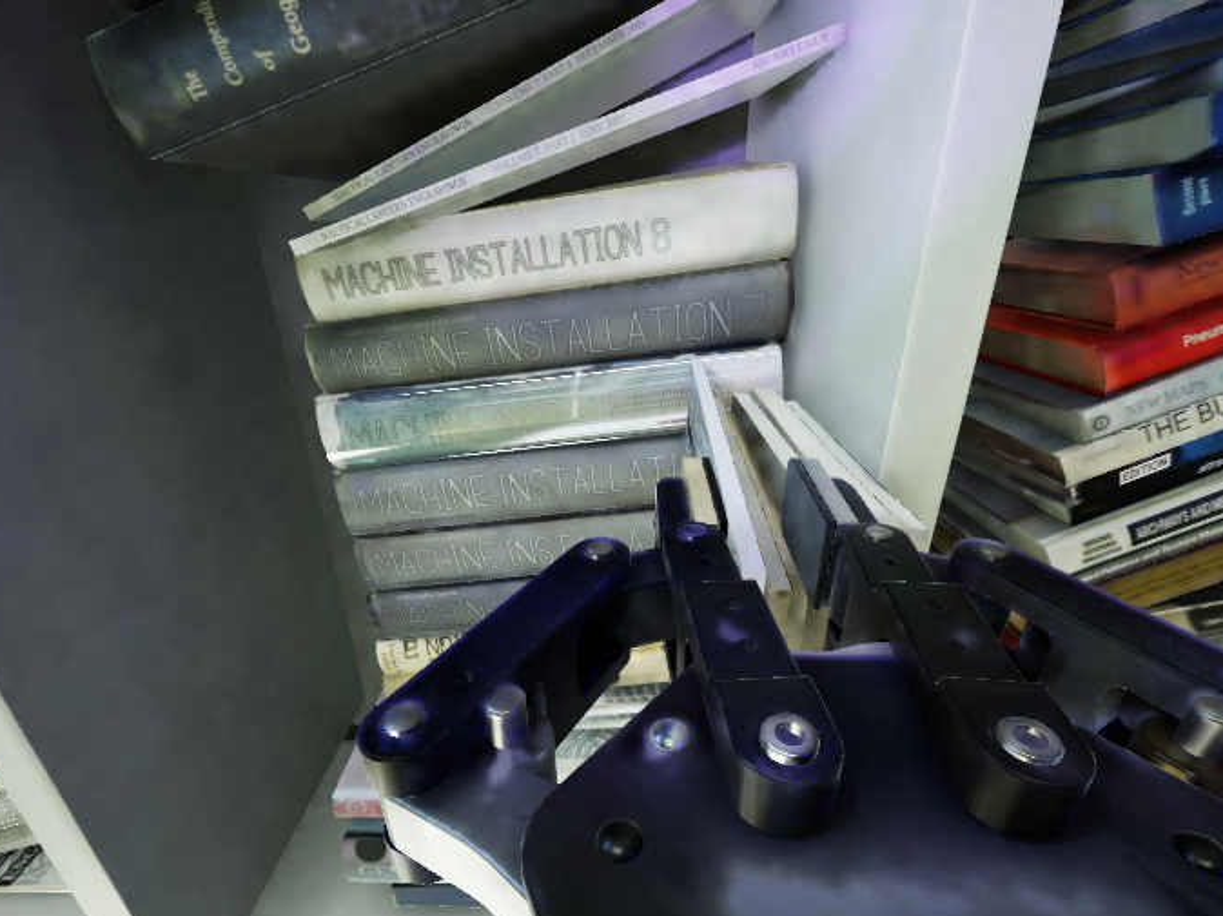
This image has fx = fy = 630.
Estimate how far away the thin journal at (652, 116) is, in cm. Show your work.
Actual size: about 24.7 cm
Edges: (301, 255), (845, 41)
Size in the image = sqrt((845 - 301)^2 + (255 - 41)^2) = 585 px
Depth = focal length * actual size / size in the image = 630 * 24.7 / 585 = 26.6 cm
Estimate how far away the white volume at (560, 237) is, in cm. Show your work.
Actual size: about 25.1 cm
Edges: (297, 275), (798, 204)
Size in the image = sqrt((798 - 297)^2 + (275 - 204)^2) = 506 px
Depth = focal length * actual size / size in the image = 630 * 25.1 / 506 = 31.3 cm
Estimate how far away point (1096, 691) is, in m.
0.097
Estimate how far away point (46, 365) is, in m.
0.294
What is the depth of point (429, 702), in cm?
8.4
